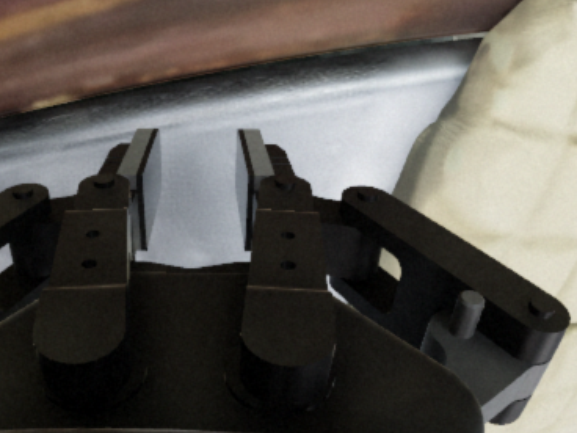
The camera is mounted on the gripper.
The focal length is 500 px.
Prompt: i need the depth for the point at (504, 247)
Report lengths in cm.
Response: 22.9

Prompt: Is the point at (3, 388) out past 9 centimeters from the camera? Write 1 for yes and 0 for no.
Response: 0

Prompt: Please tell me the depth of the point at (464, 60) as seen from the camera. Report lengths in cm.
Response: 22.1

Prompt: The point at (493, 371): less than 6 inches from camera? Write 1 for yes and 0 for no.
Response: 1

